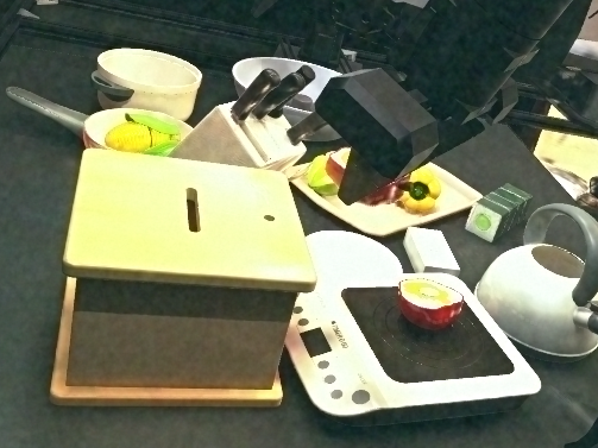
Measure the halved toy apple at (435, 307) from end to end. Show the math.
Actual size ≈ 5.0 cm
Opposite edges: (398, 292), (456, 316)
Apparent size = √((456 - 398)² + (316 - 292)²) = 63 px
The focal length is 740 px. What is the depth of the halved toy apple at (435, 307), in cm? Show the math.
Depth = focal length × actual size / apparent size = 740 × 5.0 / 63 = 58.7 cm
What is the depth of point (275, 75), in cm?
57.0
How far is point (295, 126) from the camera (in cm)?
63.5
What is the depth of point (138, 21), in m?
1.172
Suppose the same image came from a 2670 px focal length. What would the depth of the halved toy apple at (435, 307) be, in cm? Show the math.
Depth = focal length × actual size / apparent size = 2670 × 5.0 / 63 = 211.9 cm
